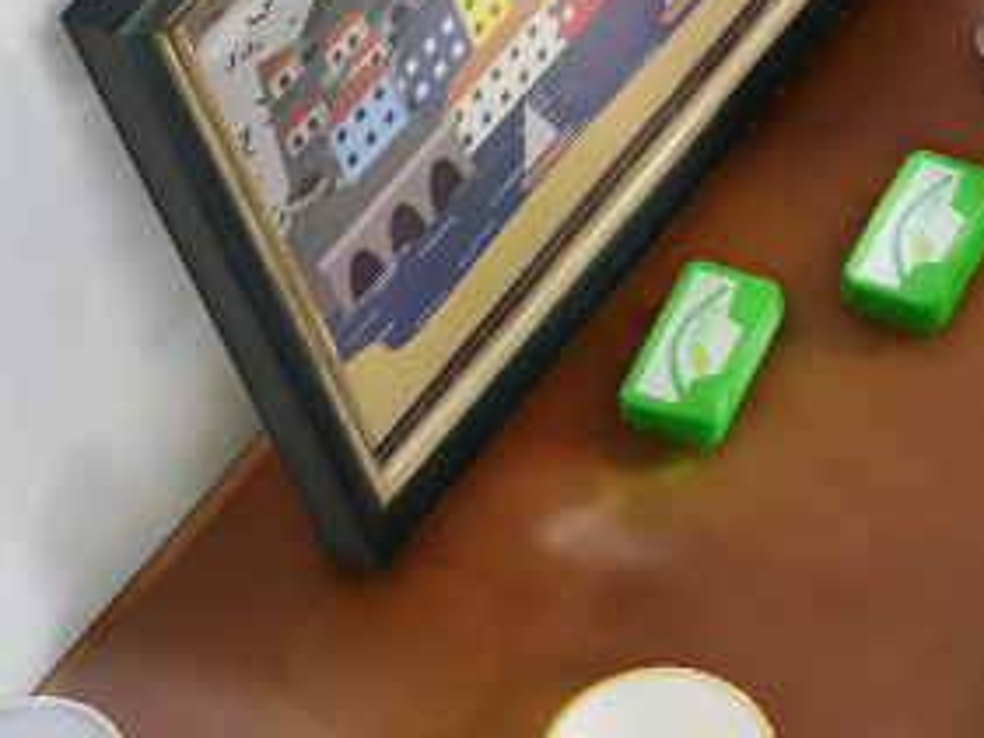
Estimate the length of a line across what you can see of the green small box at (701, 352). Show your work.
Actual size ≈ 5.1 cm
Edge pixels: (651, 328), (751, 377)
Apparent size = sqrt((751 - 651)^2 + (377 - 328)^2) = 111 px
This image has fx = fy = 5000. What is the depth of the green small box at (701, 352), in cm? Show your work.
Depth = focal length * actual size / apparent size = 5000 * 5.1 / 111 = 229.7 cm
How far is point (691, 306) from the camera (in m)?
2.278
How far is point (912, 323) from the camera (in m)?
2.279
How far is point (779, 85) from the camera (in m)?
2.366
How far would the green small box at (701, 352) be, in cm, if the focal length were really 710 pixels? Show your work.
Depth = focal length * actual size / apparent size = 710 * 5.1 / 111 = 32.6 cm
